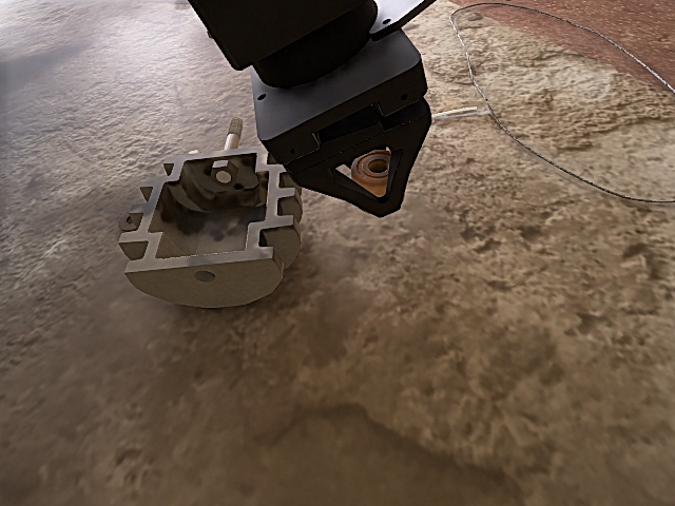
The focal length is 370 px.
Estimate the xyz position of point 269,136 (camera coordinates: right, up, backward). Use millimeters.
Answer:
(-25, 43, -135)

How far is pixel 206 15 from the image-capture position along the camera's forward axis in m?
0.112

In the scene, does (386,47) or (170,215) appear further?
(170,215)

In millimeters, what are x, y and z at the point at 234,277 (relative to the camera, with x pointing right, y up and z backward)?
(-58, -14, -206)

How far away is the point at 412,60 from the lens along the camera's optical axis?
0.126 meters

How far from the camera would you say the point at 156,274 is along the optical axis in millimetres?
199

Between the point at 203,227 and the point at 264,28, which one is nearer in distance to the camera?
the point at 264,28

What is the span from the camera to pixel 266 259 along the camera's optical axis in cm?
19.4

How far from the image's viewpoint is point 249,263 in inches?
7.70

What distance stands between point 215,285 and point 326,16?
0.148 m

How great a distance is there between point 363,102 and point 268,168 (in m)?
0.119

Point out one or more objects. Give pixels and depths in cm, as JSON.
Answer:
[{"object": "threaded bolt", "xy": [232, 135], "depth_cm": 27.5}, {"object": "grey notched open casing", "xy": [256, 216], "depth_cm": 25.5}]

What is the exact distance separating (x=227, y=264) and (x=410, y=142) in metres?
0.111

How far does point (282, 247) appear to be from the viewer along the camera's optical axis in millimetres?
220

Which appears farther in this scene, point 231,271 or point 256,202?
point 256,202

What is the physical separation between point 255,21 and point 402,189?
0.115 m

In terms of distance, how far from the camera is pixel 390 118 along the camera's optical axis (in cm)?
16.0

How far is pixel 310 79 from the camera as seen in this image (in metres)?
0.144
